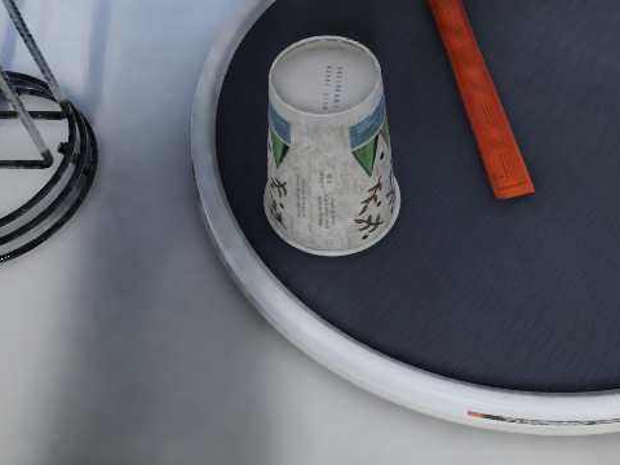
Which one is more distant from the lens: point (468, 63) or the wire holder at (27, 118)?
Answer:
point (468, 63)
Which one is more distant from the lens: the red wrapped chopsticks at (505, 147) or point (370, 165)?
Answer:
the red wrapped chopsticks at (505, 147)
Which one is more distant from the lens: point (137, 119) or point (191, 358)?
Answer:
point (137, 119)
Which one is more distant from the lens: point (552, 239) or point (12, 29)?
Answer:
point (12, 29)
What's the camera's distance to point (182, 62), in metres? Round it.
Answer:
0.60m
